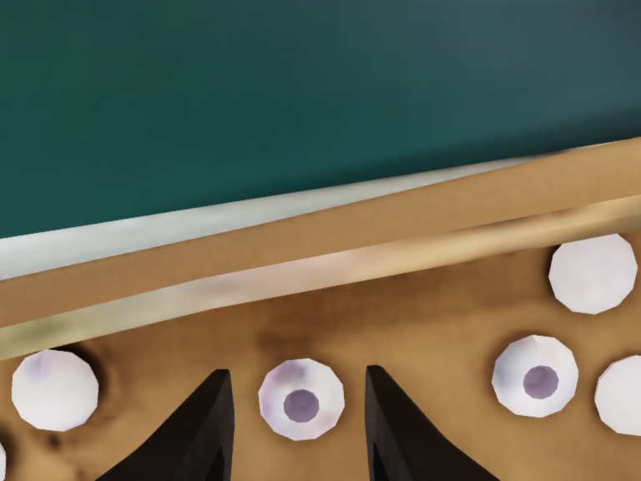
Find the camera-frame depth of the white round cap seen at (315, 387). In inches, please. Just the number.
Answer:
4.7
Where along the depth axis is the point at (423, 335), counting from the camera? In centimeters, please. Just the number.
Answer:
12.7
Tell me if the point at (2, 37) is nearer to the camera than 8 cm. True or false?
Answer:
False
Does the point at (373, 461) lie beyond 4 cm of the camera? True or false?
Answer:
True
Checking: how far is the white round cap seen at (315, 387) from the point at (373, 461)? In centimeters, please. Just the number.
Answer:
2.3
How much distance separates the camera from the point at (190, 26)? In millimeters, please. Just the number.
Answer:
126
